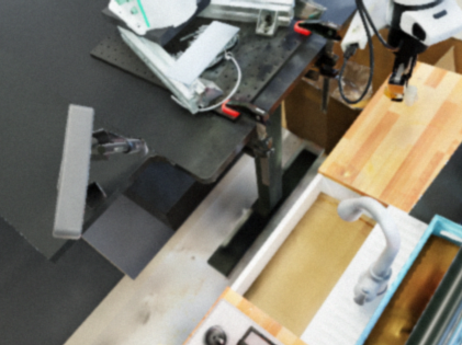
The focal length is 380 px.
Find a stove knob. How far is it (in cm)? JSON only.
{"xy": [217, 335], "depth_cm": 66.8}
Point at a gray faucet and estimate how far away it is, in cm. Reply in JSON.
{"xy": [351, 206], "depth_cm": 58.3}
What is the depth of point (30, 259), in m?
1.51
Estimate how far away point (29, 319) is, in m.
1.39
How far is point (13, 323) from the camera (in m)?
1.39
